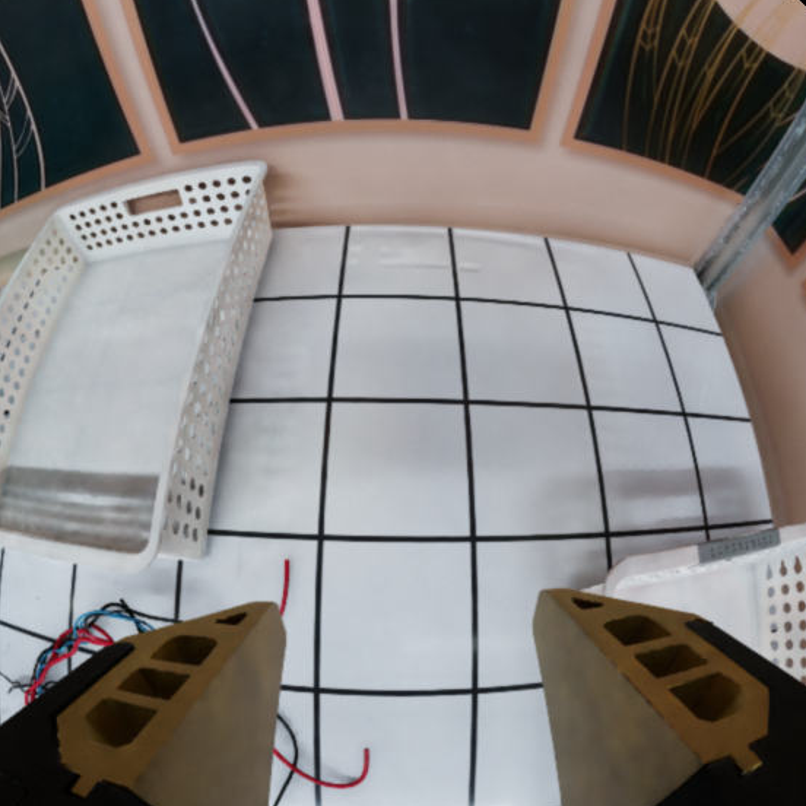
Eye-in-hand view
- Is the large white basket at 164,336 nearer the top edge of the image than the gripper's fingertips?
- Yes.
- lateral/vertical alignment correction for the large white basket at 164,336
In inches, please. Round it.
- That's 8 inches to the left and 1 inch up.
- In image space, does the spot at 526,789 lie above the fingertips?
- No.
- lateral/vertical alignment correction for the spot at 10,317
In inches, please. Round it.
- That's 14 inches to the left and 3 inches up.
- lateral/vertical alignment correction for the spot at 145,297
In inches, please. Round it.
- That's 10 inches to the left and 3 inches up.
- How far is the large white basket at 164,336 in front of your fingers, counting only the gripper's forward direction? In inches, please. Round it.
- Around 11 inches forward.
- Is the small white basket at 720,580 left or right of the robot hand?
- Right!
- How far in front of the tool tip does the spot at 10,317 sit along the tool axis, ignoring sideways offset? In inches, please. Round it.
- It's 9 inches.
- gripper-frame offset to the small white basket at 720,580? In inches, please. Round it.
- The fingertips will meet the small white basket at 720,580 after a gripper-frame move of 10 inches to the right, 5 inches down and 5 inches forward.
